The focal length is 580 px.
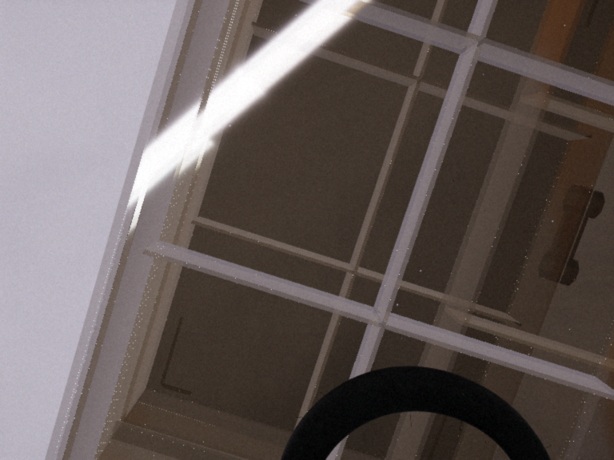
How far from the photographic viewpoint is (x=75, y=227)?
8.82 inches

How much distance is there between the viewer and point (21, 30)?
0.215 meters

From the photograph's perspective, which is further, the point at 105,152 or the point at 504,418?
the point at 105,152

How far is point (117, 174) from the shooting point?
0.222 metres

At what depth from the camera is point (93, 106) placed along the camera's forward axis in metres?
0.219

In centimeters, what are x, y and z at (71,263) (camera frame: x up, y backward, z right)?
(-1.3, -22.6, -9.1)

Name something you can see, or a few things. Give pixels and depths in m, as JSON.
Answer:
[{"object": "black ring", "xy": [384, 396], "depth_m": 0.090}]

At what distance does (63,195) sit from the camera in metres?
0.223

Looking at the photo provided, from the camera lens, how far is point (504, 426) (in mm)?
88

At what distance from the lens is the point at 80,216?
0.734 feet

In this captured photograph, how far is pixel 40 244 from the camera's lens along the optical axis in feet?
0.737

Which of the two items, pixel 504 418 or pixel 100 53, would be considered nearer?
pixel 504 418

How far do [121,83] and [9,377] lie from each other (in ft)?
0.407

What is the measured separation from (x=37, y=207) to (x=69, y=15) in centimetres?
7.3

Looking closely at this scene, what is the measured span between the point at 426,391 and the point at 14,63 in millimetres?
200

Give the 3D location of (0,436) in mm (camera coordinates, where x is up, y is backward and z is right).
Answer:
(-83, -233, -123)

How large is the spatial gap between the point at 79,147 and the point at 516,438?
0.188 metres
